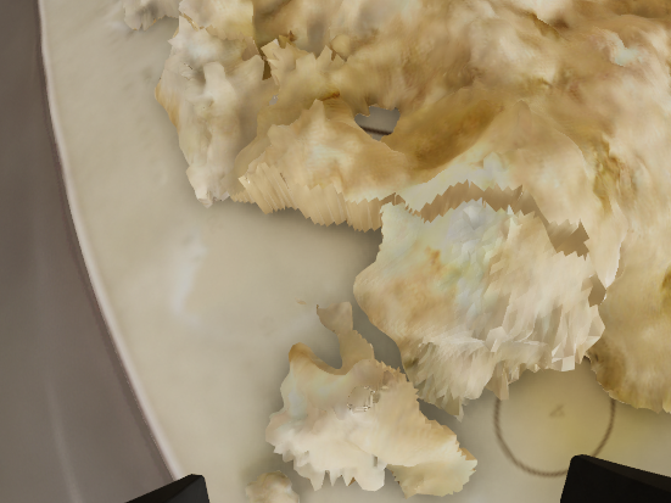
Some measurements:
Roughly how far is the spot at pixel x=423, y=423 from the spot at pixel x=627, y=160 in the actual scene?
A: 0.10m
B: 0.27m
C: 0.16m
Answer: A: 0.10m
What's the camera depth reading for the dough crumb located at x=268, y=497?
A: 0.26m
B: 0.06m
C: 0.03m
D: 0.13m
Answer: D: 0.13m
As seen in the photo, which lies farther from the camera: the spot at pixel x=423, y=423 or the spot at pixel x=205, y=89?
A: the spot at pixel x=205, y=89
B: the spot at pixel x=423, y=423
Answer: A: the spot at pixel x=205, y=89
Which one is more in the foreground, the spot at pixel x=627, y=160 or the spot at pixel x=77, y=284?
A: the spot at pixel x=627, y=160
B: the spot at pixel x=77, y=284
Answer: A: the spot at pixel x=627, y=160
